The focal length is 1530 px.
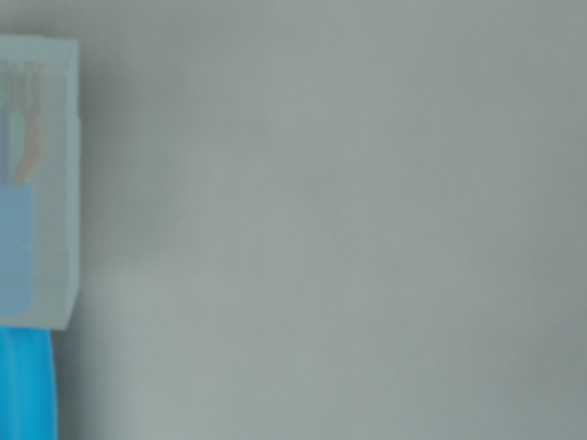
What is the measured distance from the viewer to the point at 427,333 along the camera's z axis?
0.441 feet

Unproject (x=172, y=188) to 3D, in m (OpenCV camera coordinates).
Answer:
(-0.010, -0.003, 0.129)

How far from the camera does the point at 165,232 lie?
5.09 inches

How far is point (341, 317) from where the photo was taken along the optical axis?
0.133m

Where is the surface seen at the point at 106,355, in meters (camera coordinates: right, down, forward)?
(-0.016, 0.012, 0.131)

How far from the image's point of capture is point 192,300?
0.131m

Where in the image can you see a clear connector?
(1, 106)

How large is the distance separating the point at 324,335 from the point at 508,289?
0.016m

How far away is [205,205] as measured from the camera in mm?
129

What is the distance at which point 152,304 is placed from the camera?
130 millimetres

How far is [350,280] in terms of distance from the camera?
0.132m

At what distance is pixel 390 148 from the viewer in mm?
131

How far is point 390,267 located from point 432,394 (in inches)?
0.48
